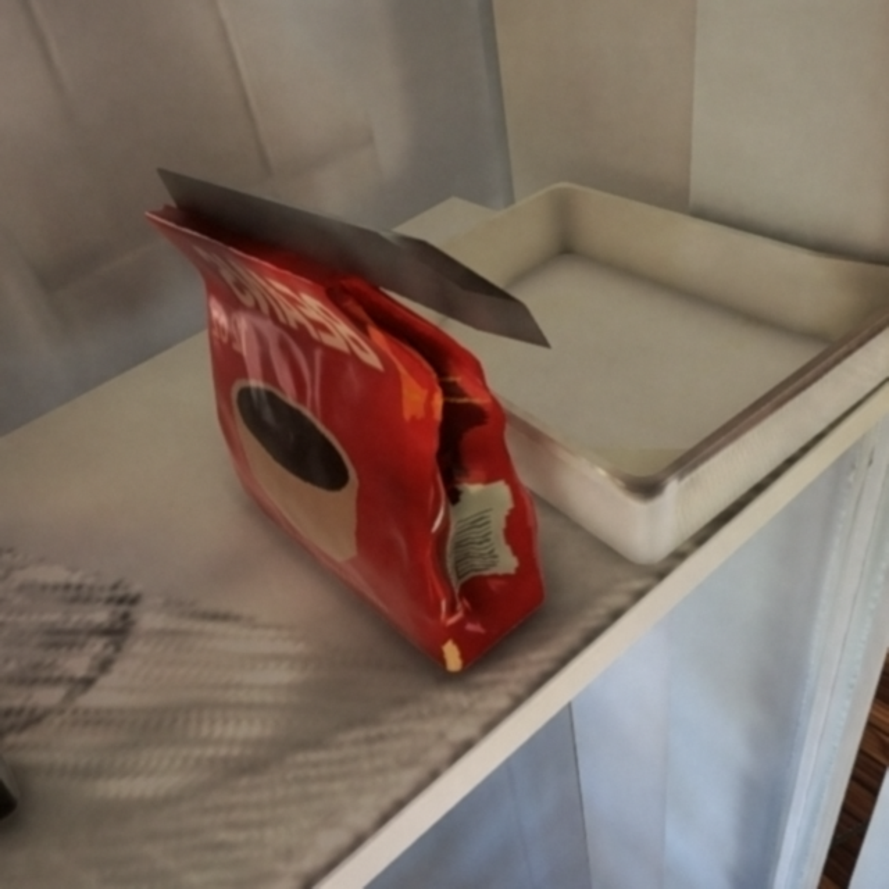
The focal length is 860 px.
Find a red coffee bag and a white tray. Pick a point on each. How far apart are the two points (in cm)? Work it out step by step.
Red coffee bag: pixel (304, 359), depth ~ 26.5 cm
White tray: pixel (689, 491), depth ~ 29.1 cm
Gap in the image plane ~ 13.3 cm
Depth gap = 29.1 - 26.5 = 2.6 cm
Straight-line distance = sqrt(gap in the image plane**2 + depth gap**2) = sqrt(13.3**2 + 2.6**2) = 13.6 cm
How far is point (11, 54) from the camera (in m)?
0.367
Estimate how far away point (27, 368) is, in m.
0.424
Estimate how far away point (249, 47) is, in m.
0.431
